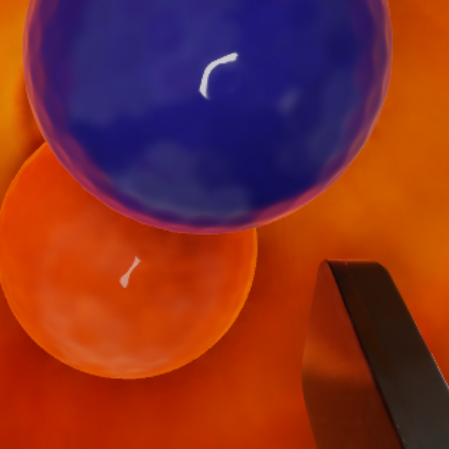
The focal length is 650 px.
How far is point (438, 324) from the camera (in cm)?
10.1
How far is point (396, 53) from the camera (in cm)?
9.5
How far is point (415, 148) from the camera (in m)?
0.101
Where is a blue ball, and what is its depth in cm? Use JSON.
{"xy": [242, 110], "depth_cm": 5.8}
